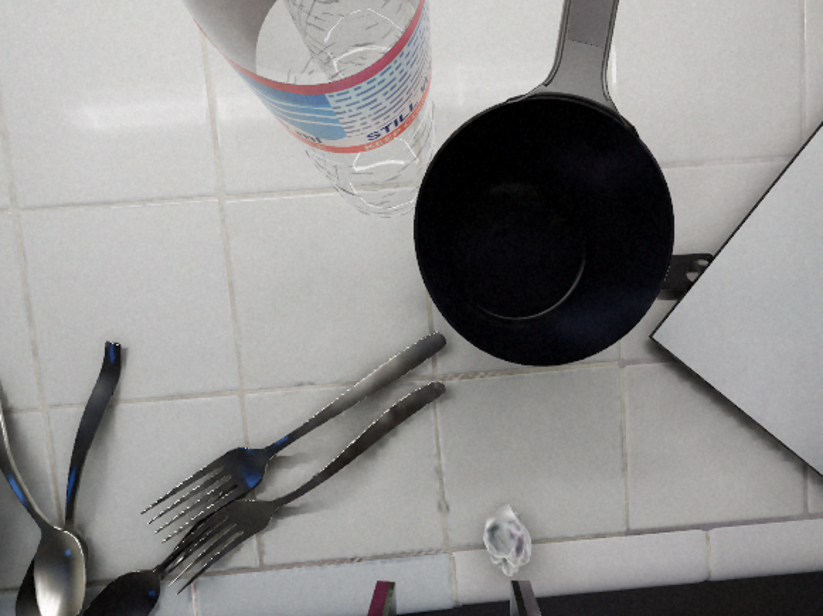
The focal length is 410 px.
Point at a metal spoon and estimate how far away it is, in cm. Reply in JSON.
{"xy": [135, 592], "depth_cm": 23.8}
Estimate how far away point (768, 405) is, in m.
0.235
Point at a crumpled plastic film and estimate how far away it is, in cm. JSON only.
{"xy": [506, 524], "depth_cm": 21.5}
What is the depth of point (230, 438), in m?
0.235
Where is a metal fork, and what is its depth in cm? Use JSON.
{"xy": [250, 462], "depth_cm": 22.9}
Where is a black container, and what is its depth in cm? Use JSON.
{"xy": [587, 230], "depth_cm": 18.6}
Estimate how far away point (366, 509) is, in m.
0.241
